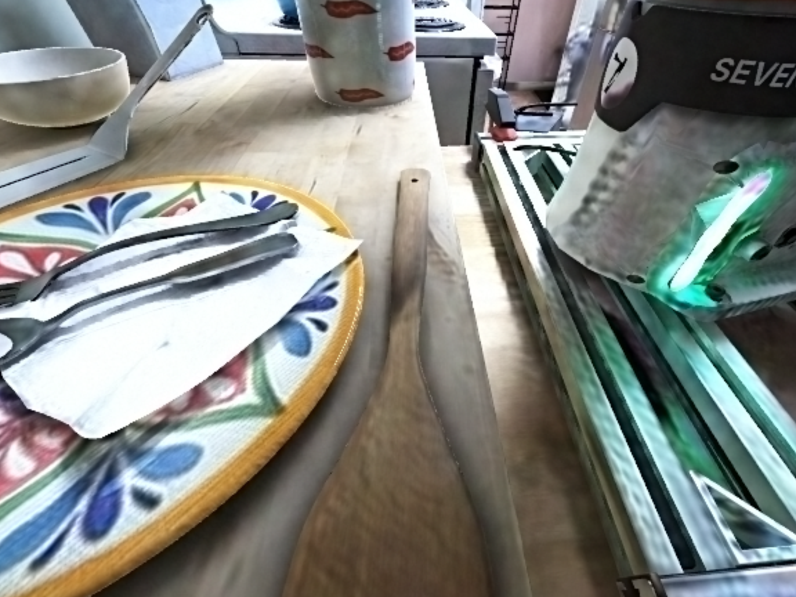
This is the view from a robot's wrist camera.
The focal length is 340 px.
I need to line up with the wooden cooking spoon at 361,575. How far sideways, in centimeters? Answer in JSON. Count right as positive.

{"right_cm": -1.4}

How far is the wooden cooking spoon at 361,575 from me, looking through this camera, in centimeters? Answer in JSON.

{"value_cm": 10.7}

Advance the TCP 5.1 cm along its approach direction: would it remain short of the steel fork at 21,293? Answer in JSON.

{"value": true}

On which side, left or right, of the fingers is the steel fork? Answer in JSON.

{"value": "left"}

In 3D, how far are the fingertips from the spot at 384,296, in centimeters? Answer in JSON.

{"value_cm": 14.3}

